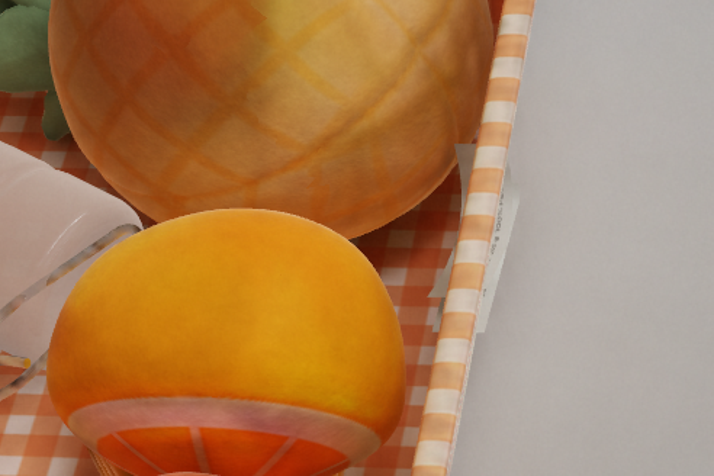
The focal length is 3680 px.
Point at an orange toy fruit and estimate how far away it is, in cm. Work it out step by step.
Position in the image: (187, 379)
Opposite edges: (49, 342), (403, 342)
Size in pixels = 403 − 49 = 354 px
Actual size ≈ 5.8 cm
Depth = focal length × actual size / size in pixels = 3680 × 5.8 / 354 = 60.3 cm
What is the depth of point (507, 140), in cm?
57.6
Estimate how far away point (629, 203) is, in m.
0.713
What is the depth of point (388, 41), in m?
0.654
